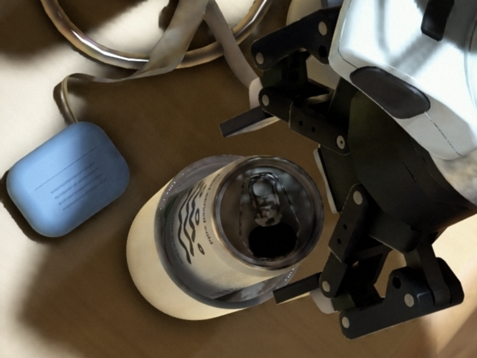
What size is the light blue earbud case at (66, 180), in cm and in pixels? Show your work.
Physical span ≈ 5.9 cm
Edges: (21, 212), (114, 146)
Span in the image = √((114 − 21)² + (212 − 146)²) = 114 px
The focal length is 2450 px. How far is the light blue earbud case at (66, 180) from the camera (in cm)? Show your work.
Depth = focal length × physical span / span in the image = 2450 × 5.9 / 114 = 126.8 cm
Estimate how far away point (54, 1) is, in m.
1.28
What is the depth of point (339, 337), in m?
1.31
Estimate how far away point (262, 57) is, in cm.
110.4
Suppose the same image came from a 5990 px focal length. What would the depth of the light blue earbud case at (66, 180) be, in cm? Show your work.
Depth = focal length × physical span / span in the image = 5990 × 5.9 / 114 = 310.0 cm
